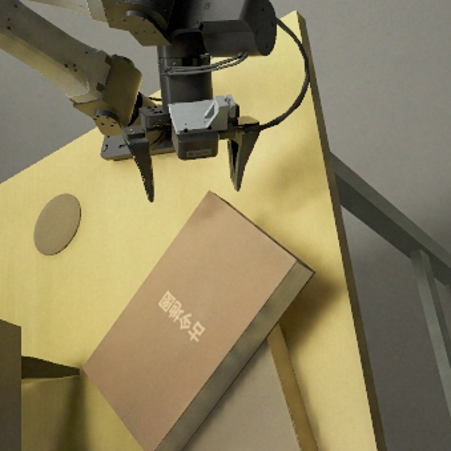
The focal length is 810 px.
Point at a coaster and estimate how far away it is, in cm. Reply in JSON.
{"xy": [60, 221], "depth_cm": 124.9}
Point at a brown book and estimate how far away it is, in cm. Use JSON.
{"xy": [178, 383], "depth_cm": 88.7}
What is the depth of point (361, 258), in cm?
177.5
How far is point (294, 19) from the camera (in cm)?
108.8
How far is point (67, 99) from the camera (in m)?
2.71
